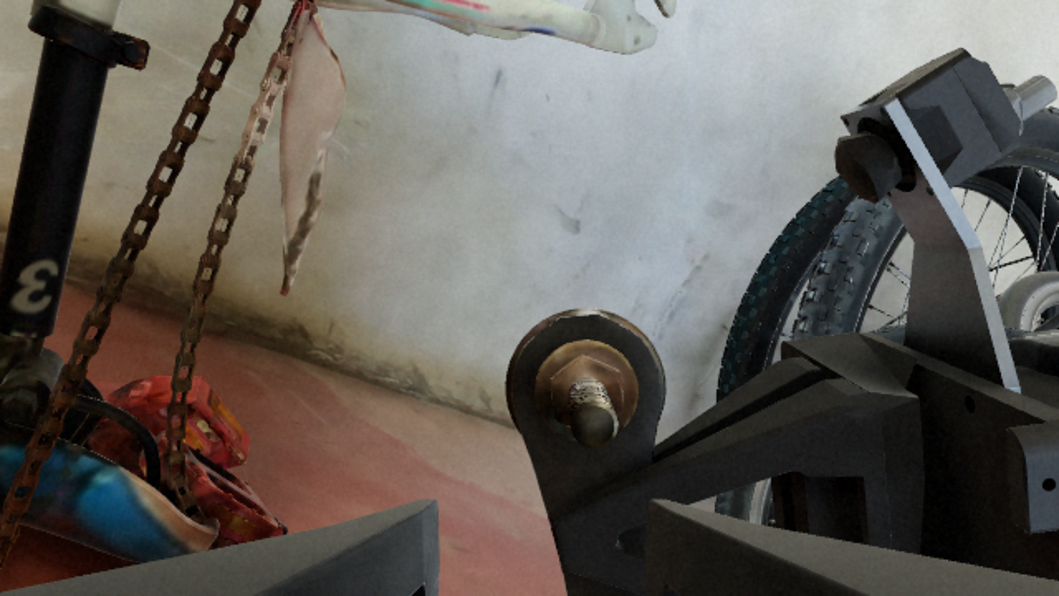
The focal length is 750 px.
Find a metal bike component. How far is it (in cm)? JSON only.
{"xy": [578, 393], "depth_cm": 16.4}
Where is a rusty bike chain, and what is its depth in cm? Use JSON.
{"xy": [20, 505], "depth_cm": 34.1}
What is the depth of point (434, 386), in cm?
99.9
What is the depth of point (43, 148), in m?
0.334
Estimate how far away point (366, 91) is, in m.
0.830
